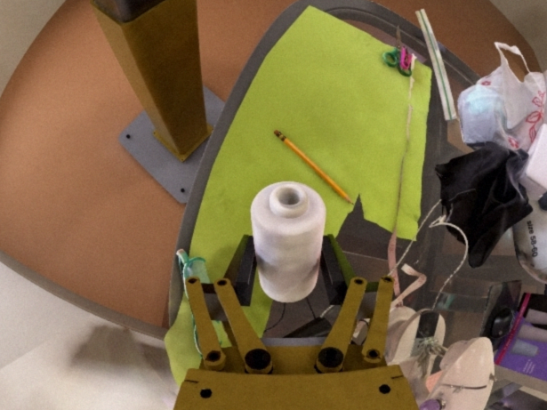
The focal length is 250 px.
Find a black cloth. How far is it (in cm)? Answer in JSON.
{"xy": [489, 202], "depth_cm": 34.3}
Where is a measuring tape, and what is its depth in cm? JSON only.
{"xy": [407, 270], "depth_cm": 34.0}
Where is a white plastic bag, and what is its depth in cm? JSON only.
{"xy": [506, 118], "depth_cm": 34.8}
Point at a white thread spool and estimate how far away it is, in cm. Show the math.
Location: (287, 269)
Opposite edges: (253, 241), (321, 241)
Apparent size = 321 - 253 = 68 px
Actual size ≈ 4.7 cm
Depth = focal length * actual size / apparent size = 250 * 4.7 / 68 = 17.3 cm
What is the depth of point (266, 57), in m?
0.337
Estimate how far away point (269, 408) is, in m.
0.063
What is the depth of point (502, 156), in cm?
32.1
